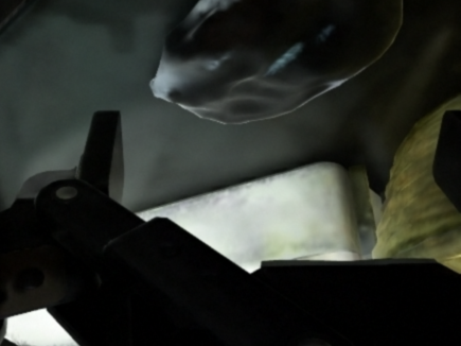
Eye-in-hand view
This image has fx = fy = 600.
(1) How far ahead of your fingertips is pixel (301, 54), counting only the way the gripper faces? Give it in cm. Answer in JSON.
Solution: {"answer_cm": 0.8}
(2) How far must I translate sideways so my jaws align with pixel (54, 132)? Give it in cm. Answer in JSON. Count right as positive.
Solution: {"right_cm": -7.5}
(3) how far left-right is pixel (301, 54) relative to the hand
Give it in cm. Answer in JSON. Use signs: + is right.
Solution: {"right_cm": 0.8}
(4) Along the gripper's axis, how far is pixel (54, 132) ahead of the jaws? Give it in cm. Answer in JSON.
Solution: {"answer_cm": 5.7}
